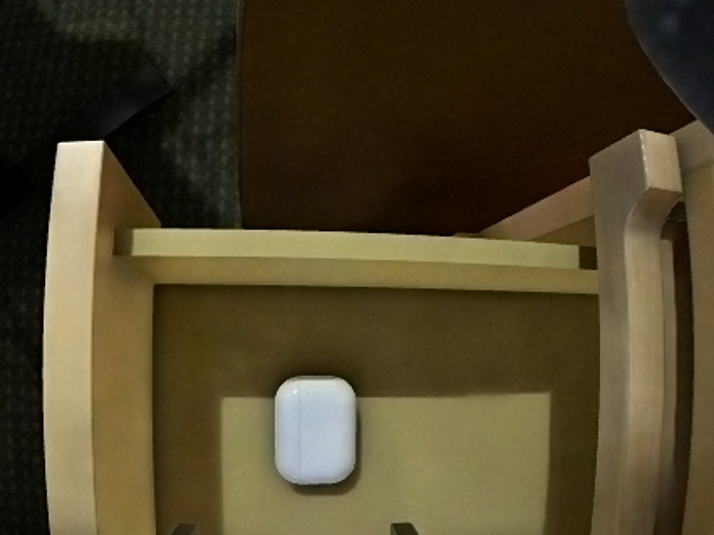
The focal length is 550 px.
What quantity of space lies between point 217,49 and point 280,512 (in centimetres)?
82.7

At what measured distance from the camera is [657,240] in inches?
7.56

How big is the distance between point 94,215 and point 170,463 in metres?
0.167

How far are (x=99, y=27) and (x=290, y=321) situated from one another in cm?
84.1

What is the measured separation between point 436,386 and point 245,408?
4.46 inches

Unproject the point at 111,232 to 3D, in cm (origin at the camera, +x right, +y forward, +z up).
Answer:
(-9.6, 20.3, 1.5)

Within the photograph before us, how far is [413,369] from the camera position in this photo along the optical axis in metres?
0.321

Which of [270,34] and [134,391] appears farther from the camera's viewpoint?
[270,34]

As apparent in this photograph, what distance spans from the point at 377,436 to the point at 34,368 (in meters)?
0.696

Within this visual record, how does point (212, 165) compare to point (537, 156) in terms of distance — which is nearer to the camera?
point (537, 156)

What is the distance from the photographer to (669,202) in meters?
0.183

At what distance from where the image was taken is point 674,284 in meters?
0.195

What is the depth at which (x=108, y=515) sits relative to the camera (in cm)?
18.2

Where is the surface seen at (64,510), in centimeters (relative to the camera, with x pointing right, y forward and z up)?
(-10.4, 16.4, -8.6)

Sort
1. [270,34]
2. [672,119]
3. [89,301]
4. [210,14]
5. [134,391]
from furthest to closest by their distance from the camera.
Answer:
[210,14] > [672,119] > [270,34] > [134,391] > [89,301]

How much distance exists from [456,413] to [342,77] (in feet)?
0.706

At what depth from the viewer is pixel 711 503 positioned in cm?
15.1

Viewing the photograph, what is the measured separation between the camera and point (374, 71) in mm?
317

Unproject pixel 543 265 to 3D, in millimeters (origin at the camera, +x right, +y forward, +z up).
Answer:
(85, 241, 2)

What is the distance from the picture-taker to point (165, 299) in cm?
29.9

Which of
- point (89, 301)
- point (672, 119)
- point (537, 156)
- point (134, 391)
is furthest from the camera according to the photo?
point (537, 156)

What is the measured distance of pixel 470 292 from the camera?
33.5 cm

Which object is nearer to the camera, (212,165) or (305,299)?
(305,299)
